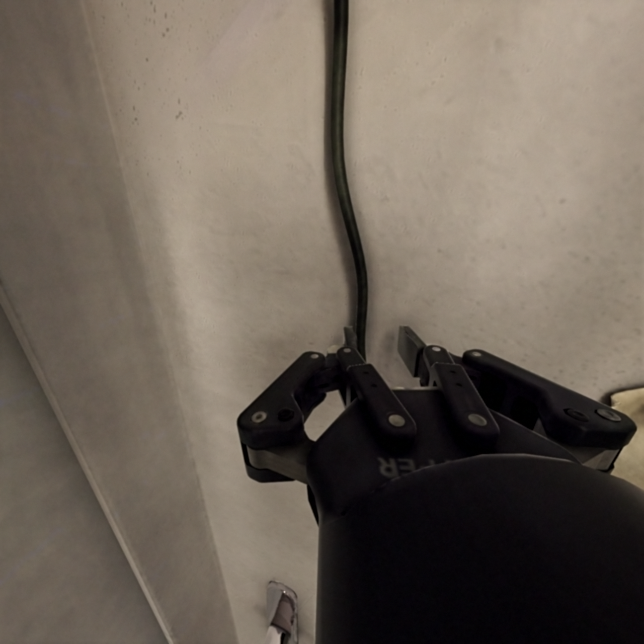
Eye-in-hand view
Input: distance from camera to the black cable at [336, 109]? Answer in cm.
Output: Roughly 13.4 centimetres
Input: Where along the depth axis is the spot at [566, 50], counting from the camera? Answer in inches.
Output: Roughly 4.6 inches
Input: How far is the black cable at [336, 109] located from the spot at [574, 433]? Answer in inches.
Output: Roughly 7.4 inches
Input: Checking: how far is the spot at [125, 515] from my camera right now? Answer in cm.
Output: Roughly 26.0 centimetres
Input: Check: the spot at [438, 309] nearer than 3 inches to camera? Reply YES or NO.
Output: NO
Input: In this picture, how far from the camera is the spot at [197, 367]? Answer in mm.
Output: Roughly 278 millimetres
